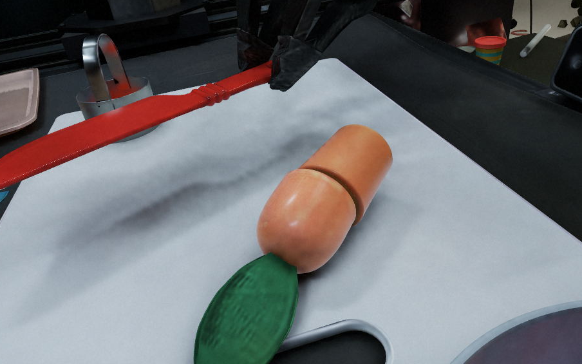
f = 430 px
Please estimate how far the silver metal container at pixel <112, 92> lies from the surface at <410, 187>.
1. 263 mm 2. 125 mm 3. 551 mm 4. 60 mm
1
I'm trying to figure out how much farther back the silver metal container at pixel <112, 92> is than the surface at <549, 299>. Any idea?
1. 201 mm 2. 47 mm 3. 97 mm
1
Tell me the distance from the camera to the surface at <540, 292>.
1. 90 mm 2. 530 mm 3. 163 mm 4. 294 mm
3
